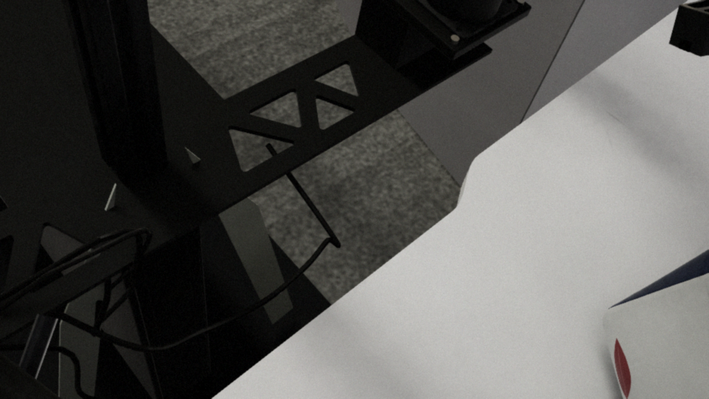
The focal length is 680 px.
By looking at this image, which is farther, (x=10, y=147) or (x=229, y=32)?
(x=229, y=32)

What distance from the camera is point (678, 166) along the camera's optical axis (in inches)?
23.25

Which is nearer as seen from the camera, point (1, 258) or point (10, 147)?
point (10, 147)

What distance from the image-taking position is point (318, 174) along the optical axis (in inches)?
55.38

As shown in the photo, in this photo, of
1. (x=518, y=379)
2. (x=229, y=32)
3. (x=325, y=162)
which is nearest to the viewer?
(x=518, y=379)

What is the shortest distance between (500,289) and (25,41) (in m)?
0.475

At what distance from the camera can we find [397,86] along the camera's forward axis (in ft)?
2.167

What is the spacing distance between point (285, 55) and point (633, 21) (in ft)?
2.818

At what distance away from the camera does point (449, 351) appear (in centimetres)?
46.0

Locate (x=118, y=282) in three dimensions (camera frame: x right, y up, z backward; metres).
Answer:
(-0.205, -0.072, -0.592)

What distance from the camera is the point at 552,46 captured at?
106.1 centimetres

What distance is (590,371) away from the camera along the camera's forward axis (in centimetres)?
46.7

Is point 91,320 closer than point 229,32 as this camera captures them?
Yes

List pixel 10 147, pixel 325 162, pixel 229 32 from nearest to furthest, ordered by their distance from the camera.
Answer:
pixel 10 147
pixel 325 162
pixel 229 32

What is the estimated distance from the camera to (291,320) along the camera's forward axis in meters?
1.051

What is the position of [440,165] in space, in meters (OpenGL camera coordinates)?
(0.184, 0.072, -1.468)

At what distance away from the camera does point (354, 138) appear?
1.478 metres

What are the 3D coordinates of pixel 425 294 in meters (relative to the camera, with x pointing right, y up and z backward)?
(0.050, -0.067, -0.482)

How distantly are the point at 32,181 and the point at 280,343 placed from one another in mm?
558

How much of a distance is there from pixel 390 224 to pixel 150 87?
91.1 cm

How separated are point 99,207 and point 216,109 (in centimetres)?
13.8

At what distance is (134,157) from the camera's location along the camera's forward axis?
1.738 feet

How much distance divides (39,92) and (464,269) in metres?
0.394
